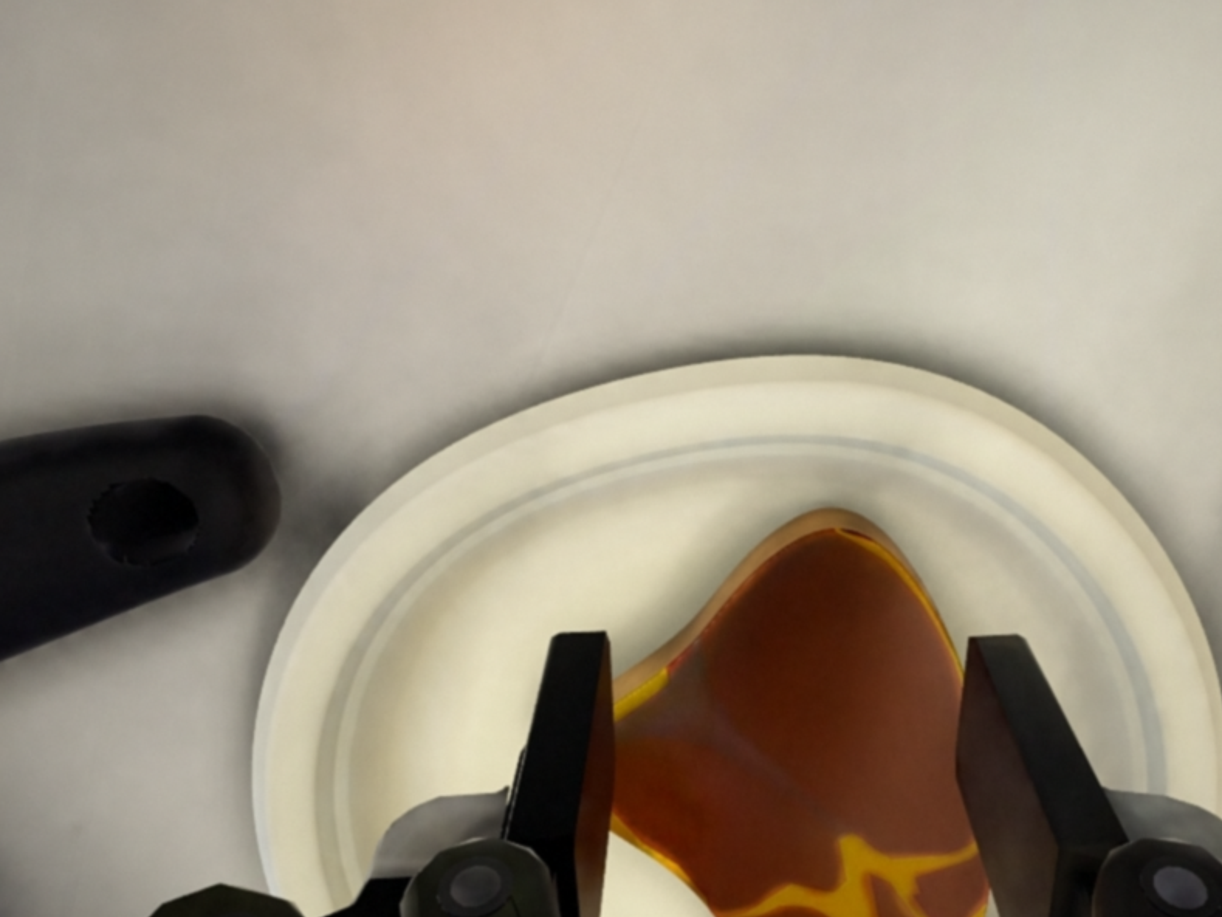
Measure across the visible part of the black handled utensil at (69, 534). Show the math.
Real span ≈ 2.9 cm
Edge pixels: (33, 433), (101, 620)
Span in the image = sqrt((101 - 33)^2 + (620 - 433)^2) = 199 px
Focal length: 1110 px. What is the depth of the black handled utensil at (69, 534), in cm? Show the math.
Depth = focal length * real span / span in the image = 1110 * 2.9 / 199 = 16.2 cm
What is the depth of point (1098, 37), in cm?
15.9
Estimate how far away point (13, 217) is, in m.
0.167
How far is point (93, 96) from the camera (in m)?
0.163
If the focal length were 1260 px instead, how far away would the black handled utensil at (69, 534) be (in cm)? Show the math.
Depth = focal length * real span / span in the image = 1260 * 2.9 / 199 = 18.4 cm
